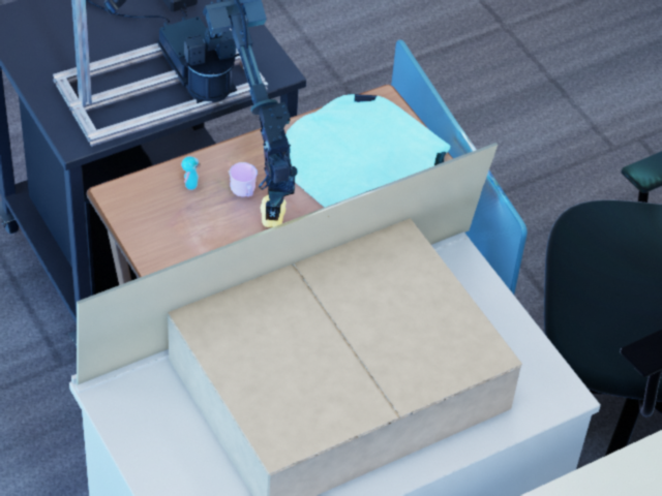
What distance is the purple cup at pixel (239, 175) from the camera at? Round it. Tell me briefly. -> About 3.4 m.
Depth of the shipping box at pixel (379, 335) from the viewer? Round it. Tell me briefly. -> 3.1 m from the camera.
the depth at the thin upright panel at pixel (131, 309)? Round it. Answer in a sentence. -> The thin upright panel at pixel (131, 309) sits about 3.0 m away.
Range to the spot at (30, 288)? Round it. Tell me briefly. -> 4.1 m from the camera.
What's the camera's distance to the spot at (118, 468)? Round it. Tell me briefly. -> Around 3.1 m.
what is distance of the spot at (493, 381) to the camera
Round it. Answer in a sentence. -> Its depth is about 3.1 m.
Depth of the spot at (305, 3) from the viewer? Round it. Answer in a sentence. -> I'd estimate 4.8 m.
